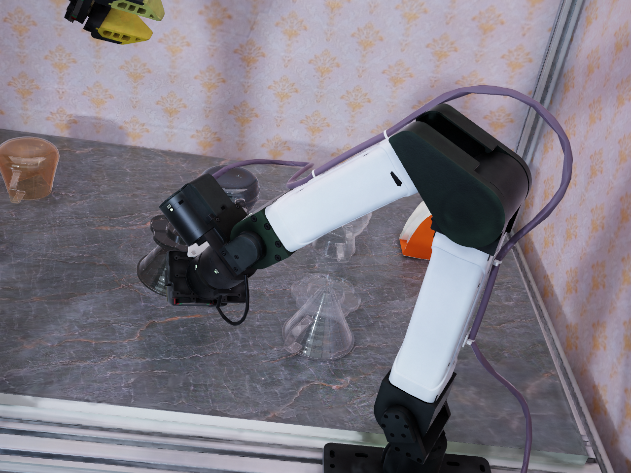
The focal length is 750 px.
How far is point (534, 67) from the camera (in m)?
1.427
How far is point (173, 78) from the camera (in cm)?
144.1
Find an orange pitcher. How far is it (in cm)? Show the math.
Pixel: (26, 170)
Endpoints: (29, 136), (29, 199)
Apparent size = 199 - 136 = 63 px
Real size ≈ 11.1 cm
Depth = focal length × real size / apparent size = 750 × 11.1 / 63 = 132.1 cm
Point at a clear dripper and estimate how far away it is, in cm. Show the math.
Pixel: (324, 321)
Endpoints: (313, 359), (330, 276)
Apparent size = √((330 - 313)² + (359 - 276)²) = 85 px
Real size ≈ 12.3 cm
Depth = focal length × real size / apparent size = 750 × 12.3 / 85 = 108.5 cm
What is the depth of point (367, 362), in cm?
106.0
